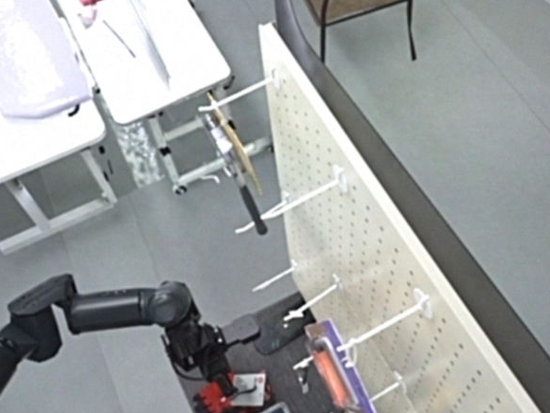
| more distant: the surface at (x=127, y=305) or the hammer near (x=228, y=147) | The surface at (x=127, y=305). |
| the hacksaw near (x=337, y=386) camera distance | 904 mm. |
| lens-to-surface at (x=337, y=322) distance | 1215 mm. |
